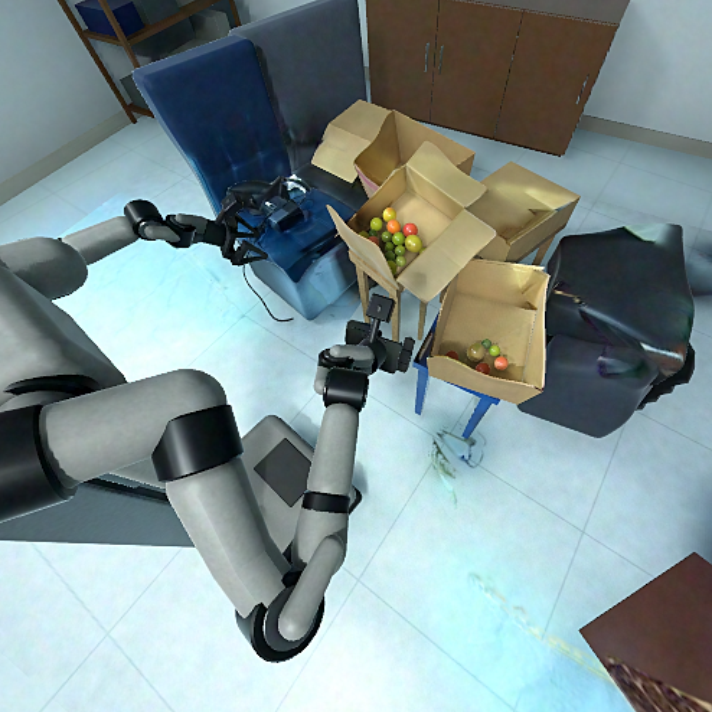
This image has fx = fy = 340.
(1) Tell me if the surface at column 464, row 232 is nearer to the camera than 46cm. Reply YES or NO.
Solution: NO.
(2) How far is the surface at column 276, row 657 from the open brown cardboard box at column 424, row 183? Give it in cm.
Solution: Around 122.6cm.
(3) If I'm looking through this camera, how far away is the open brown cardboard box at column 424, row 183? Give it in cm.
Solution: Around 114.0cm.
(4) How far does the camera sit from the surface at column 440, row 288? Give it in cm.
Solution: Around 100.9cm.
(5) Compute the depth of the surface at column 402, row 352 in camera coordinates. Give it in cm.
Solution: Around 64.3cm.
